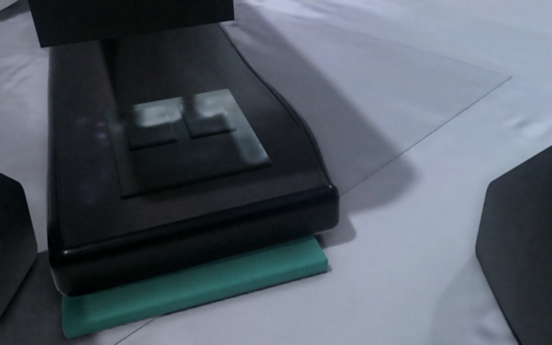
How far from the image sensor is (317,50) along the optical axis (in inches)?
5.49

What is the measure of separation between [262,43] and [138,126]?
0.061 meters

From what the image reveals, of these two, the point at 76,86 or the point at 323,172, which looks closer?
the point at 323,172

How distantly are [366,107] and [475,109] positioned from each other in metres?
0.022

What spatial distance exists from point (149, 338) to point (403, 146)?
57 millimetres

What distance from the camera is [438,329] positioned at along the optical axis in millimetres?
71

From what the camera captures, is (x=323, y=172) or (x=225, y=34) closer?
(x=323, y=172)

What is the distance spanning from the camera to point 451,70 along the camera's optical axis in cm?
12.9

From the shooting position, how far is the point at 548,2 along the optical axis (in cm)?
16.4

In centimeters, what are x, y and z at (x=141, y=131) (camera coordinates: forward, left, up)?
(9.1, 2.1, 0.6)

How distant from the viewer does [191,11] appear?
0.236 feet

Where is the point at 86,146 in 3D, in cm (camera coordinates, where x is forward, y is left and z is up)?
(9.0, 3.0, 0.4)

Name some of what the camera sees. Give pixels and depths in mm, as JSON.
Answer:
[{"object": "black stapler", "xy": [169, 159], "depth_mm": 85}]

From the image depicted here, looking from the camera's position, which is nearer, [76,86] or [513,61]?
[76,86]

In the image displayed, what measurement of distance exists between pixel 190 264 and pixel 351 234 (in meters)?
0.025

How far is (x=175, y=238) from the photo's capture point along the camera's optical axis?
74 millimetres

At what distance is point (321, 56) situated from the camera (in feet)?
0.448

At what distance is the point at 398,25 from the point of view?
0.500ft
